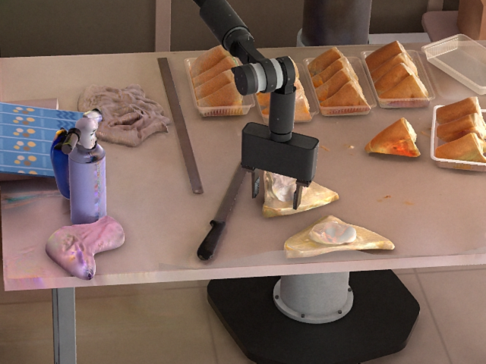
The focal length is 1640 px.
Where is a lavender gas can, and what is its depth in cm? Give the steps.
Pixel: (92, 192)
Edges: (69, 168), (105, 165)
Size in the image = √((105 - 69)² + (168 - 165)²) = 36 px
Actual size ≈ 6.8 cm
Distance from the camera = focal length · actual size / size in the image = 1640 · 6.8 / 36 = 309.8 cm
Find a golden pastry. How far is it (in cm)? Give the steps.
Pixel: (396, 143)
Edges: (392, 153), (395, 122)
Size in the image = √((395 - 392)² + (153 - 122)²) = 31 px
Actual size ≈ 6.5 cm
Distance from the camera = focal length · actual size / size in the image = 1640 · 6.5 / 31 = 343.9 cm
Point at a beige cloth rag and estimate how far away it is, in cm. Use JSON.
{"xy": [124, 108], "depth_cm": 340.4}
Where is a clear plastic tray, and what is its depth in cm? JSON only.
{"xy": [449, 58], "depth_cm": 370.3}
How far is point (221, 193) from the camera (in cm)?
322.8
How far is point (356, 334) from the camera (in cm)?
423.1
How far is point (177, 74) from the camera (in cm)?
359.6
